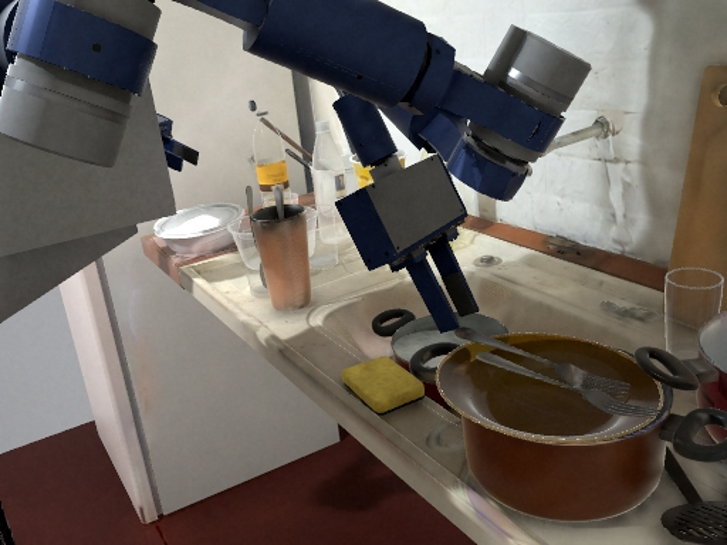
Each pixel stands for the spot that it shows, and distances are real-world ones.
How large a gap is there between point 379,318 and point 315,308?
10.9 centimetres

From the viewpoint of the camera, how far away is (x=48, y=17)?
1.341 ft

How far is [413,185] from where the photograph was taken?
2.627 feet

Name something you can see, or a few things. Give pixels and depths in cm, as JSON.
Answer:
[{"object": "fork", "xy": [565, 371], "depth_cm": 76.0}, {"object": "metal wall tap", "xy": [598, 128], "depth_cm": 112.8}, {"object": "tumbler", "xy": [279, 247], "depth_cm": 116.5}]

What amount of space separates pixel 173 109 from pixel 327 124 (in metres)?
0.51

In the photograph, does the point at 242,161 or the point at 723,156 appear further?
the point at 242,161

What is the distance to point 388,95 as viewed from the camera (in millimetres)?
511

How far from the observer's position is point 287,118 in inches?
75.97

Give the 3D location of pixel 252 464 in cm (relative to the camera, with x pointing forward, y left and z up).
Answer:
(214.5, 33.1, -57.1)

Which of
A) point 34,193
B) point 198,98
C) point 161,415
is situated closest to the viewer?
point 34,193

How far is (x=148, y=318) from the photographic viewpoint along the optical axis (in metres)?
1.87

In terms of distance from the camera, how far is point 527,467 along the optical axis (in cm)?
66.2

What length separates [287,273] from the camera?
1185 millimetres

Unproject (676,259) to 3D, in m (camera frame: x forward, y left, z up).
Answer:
(1.015, -0.439, 0.019)

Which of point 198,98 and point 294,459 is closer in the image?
point 198,98

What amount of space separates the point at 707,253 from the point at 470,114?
58.4 centimetres

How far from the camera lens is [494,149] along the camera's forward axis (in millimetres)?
566

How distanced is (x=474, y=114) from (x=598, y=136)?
26.59 inches
